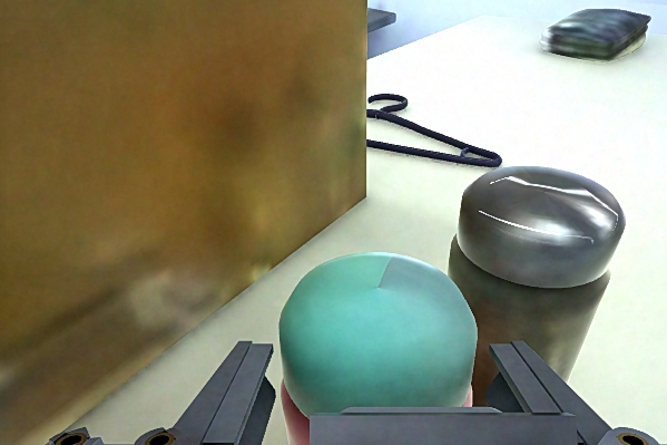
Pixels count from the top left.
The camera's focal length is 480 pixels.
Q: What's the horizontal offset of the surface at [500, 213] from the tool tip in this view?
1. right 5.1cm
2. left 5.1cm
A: 1
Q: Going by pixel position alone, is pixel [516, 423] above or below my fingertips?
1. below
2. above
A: 1
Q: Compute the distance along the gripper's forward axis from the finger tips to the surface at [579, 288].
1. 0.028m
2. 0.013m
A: 1
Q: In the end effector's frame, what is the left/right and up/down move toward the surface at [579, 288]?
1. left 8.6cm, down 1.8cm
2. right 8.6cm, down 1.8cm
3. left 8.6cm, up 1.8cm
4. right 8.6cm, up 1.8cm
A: 4
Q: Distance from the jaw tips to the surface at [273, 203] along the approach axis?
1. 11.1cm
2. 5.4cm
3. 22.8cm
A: 3
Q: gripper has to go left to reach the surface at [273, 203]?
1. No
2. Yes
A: 2
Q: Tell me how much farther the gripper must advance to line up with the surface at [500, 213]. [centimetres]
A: 3.1cm.
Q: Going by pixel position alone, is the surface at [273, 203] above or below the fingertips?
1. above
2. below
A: 1
